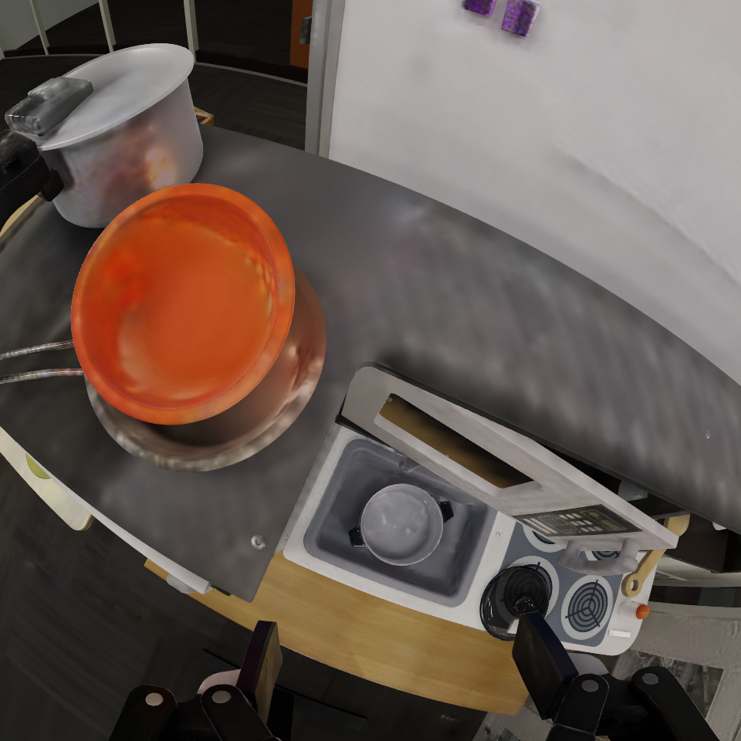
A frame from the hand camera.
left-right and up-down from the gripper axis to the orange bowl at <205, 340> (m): left by 0.100; up by 0.112
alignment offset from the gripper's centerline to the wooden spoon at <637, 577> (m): right by 0.288; down by 0.141
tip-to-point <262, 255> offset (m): left by 0.064; up by 0.152; forward by 0.055
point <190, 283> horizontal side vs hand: left
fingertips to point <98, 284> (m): 0.202
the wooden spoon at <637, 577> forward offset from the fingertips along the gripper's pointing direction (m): 0.194
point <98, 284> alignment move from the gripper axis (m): left by 0.144; up by 0.139
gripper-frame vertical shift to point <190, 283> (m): up by 0.143
